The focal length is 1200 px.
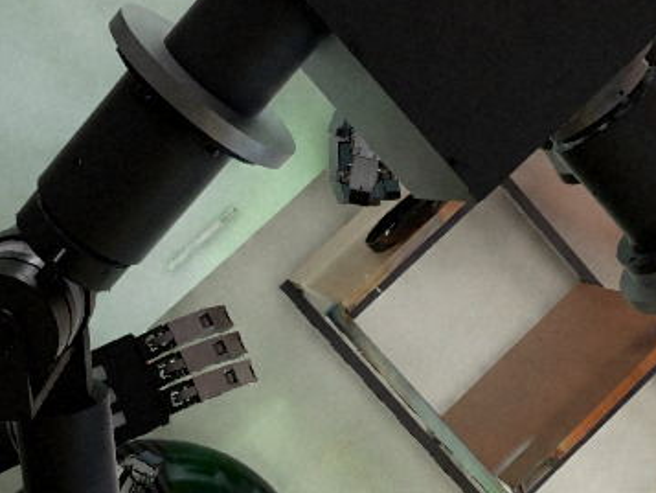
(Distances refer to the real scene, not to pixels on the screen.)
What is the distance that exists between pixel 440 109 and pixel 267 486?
2.988 feet

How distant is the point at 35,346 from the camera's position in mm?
867

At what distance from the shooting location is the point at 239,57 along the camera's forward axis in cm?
84.0

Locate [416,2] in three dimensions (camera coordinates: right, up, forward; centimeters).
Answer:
(6.0, 16.6, 81.6)

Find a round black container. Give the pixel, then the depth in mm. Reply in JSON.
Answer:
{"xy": [410, 208], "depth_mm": 1606}

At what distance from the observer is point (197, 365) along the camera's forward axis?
1.265m

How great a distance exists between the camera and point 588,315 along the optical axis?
179.9 centimetres

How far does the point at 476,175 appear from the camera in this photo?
832 millimetres

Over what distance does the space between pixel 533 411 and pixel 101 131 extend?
96.7cm

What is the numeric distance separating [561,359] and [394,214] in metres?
0.345

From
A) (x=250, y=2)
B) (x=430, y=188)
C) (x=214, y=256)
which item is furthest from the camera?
(x=214, y=256)

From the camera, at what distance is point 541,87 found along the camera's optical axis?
0.837 metres

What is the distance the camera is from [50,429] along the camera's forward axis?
1000 mm

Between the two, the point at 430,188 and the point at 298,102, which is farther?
the point at 298,102

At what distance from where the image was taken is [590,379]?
1619mm

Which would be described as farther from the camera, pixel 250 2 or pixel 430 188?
pixel 430 188

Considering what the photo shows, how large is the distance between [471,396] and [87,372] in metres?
0.961

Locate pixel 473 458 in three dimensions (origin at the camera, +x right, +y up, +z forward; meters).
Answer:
(0.180, -0.263, 1.514)
